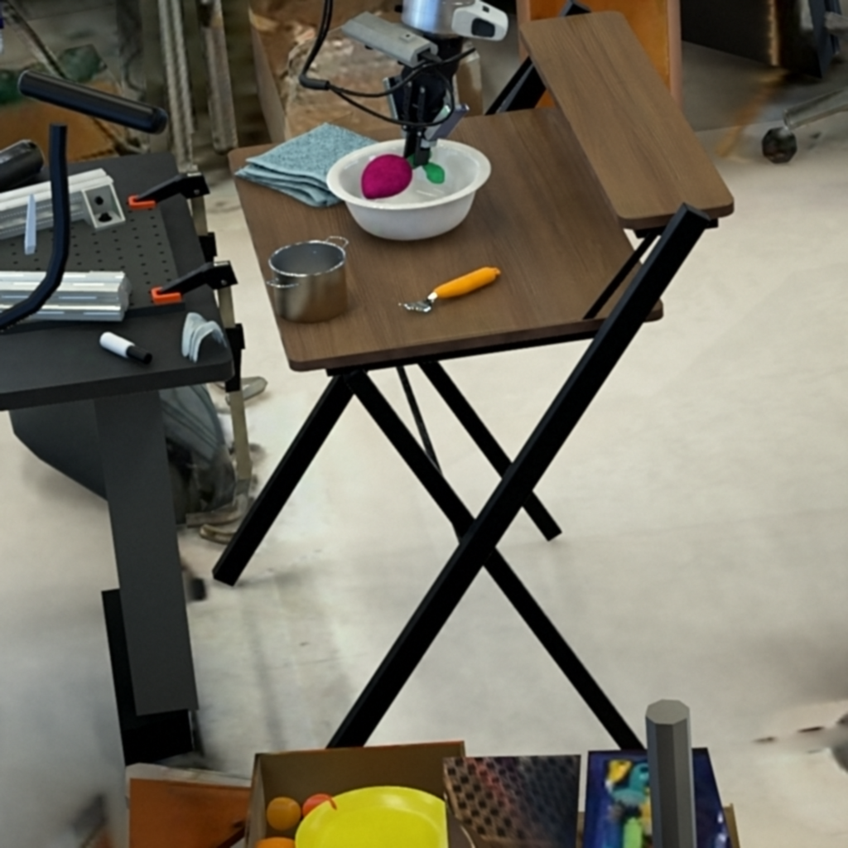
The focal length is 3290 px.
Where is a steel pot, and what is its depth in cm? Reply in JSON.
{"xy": [322, 285], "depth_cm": 392.4}
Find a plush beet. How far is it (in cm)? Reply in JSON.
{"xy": [389, 175], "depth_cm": 411.5}
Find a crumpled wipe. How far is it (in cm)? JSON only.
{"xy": [190, 337], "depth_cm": 382.4}
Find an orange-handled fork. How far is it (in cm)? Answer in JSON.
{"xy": [488, 277], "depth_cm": 399.6}
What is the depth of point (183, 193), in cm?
416.4
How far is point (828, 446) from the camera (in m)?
4.971
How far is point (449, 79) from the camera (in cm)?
408.8
